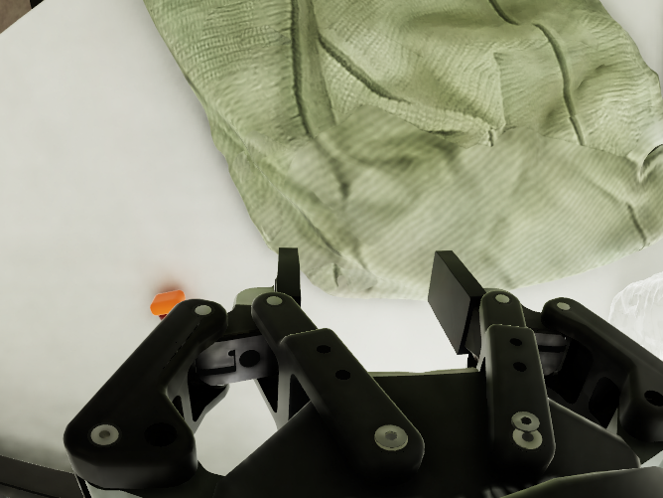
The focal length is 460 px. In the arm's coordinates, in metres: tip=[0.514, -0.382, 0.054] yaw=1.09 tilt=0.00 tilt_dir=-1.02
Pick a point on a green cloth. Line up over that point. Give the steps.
Green cloth: pixel (325, 18)
Going straight down, the gripper lands at: (347, 225)
Offset right in the image ≈ -0.015 m
Offset up in the image ≈ 0.094 m
Image right, in the arm's axes = (cos(yaw), sin(yaw)) = (cos(1.09), sin(1.09)) = (0.462, 0.887)
Image up, in the arm's axes = (-sin(yaw), cos(yaw)) = (-0.887, 0.462)
Move = offset right × image right + offset up × image up = -0.015 × (0.462, 0.887) + 0.094 × (-0.887, 0.462) = (-0.090, 0.030) m
New position = tip + move = (0.514, -0.382) + (-0.090, 0.030) = (0.424, -0.352) m
Length of the move = √((-0.090)² + 0.030²) = 0.095 m
Lined up to begin with (within 0.02 m)? 0.095 ≥ 0.02, so no
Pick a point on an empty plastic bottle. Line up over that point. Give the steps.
Empty plastic bottle: pixel (644, 306)
Going straight down, the gripper lands at: (347, 225)
Offset right in the image ≈ 0.202 m
Offset up in the image ≈ -0.050 m
Image right, in the arm's axes = (cos(yaw), sin(yaw)) = (cos(1.09), sin(1.09)) = (0.462, 0.887)
Image up, in the arm's axes = (-sin(yaw), cos(yaw)) = (-0.887, 0.462)
Move = offset right × image right + offset up × image up = 0.202 × (0.462, 0.887) + (-0.050) × (-0.887, 0.462) = (0.138, 0.156) m
New position = tip + move = (0.514, -0.382) + (0.138, 0.156) = (0.652, -0.226) m
Length of the move = √(0.138² + 0.156²) = 0.208 m
Lined up to begin with (within 0.02 m)? 0.208 ≥ 0.02, so no
